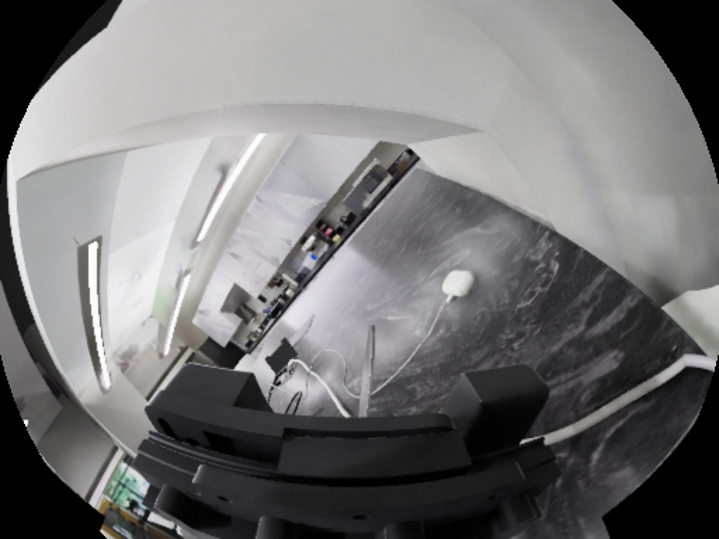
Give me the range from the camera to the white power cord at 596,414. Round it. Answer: ~10 cm
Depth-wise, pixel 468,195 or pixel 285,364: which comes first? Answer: pixel 468,195
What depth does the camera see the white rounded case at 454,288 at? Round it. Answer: ~36 cm
